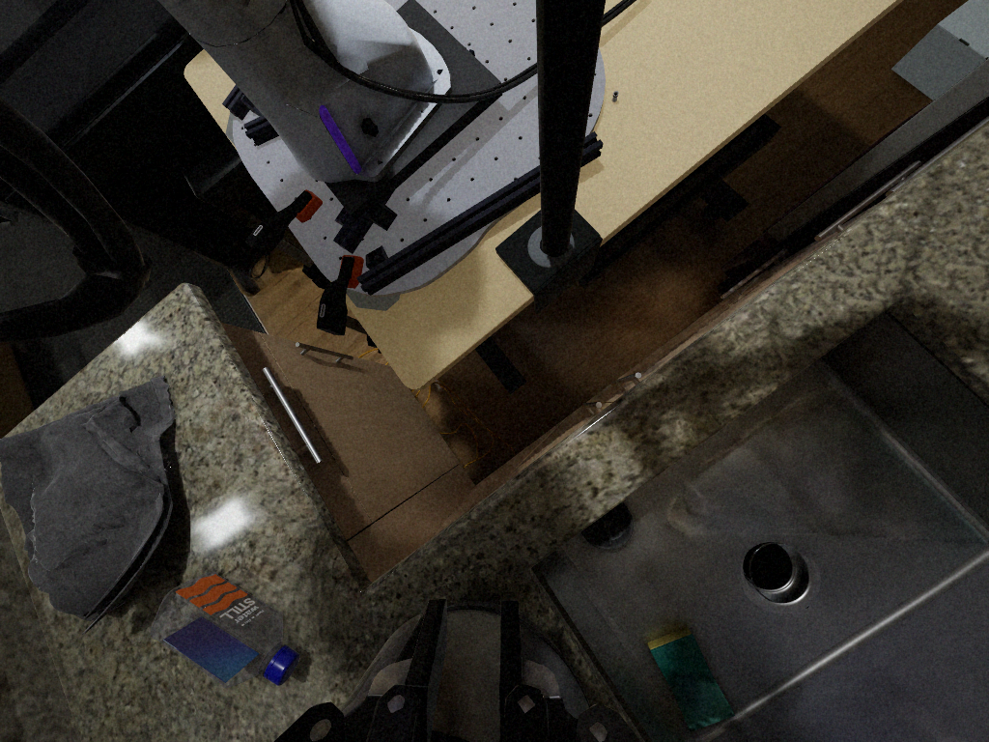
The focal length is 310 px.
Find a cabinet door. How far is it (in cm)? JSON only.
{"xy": [348, 423], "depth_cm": 70.9}
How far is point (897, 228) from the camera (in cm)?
35.6
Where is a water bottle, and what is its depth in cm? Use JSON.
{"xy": [242, 624], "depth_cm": 38.3}
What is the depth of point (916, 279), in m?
0.35
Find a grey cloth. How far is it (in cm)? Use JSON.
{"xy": [98, 464], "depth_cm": 44.9}
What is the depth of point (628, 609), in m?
0.49
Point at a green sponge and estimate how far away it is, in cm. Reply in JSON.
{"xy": [683, 672], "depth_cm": 45.5}
